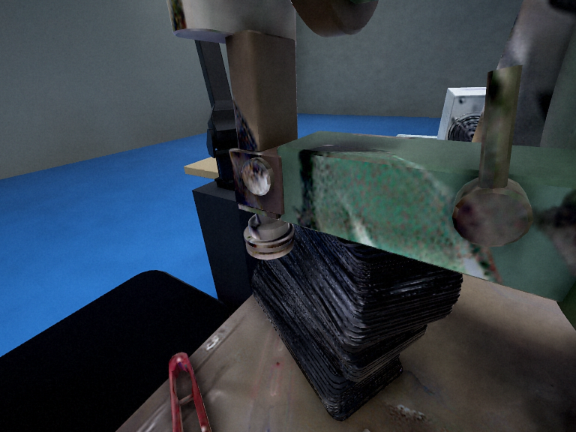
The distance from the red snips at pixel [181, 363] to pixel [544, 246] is 0.24 meters.
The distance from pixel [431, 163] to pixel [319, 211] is 0.05 meters.
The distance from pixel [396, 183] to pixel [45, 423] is 0.64 meters.
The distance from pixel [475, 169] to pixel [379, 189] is 0.03 meters.
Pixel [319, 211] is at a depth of 0.12 meters.
